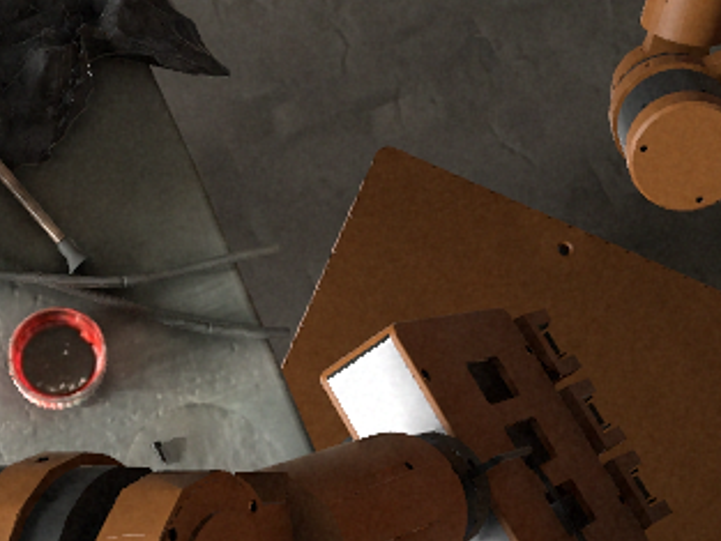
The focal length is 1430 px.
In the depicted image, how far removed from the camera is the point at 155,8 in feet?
2.515

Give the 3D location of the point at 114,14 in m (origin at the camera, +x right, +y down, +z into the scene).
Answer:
(-0.131, -0.135, 0.749)

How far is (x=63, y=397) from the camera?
27.38 inches

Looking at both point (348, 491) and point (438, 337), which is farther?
point (438, 337)

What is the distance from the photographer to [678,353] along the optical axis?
1101mm

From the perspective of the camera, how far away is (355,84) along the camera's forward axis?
58.07 inches

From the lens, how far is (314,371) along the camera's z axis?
1.048 meters

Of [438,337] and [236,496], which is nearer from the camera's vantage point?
[236,496]

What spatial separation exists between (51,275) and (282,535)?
1.223ft

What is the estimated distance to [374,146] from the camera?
145.6cm

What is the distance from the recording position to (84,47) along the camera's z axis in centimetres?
74.8

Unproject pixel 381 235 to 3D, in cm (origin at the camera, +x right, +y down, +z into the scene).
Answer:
(1.6, -2.6, 109.1)

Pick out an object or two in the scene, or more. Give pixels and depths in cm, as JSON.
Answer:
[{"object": "dark cloth rag", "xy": [100, 3], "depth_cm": 76.8}, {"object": "long dark hose", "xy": [33, 279], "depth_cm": 72.1}]

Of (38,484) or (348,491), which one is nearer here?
(38,484)

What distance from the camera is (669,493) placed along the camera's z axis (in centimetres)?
106.4

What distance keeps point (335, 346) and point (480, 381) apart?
0.496 m

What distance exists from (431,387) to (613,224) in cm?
100.2

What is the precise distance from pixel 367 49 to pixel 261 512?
1.156 metres
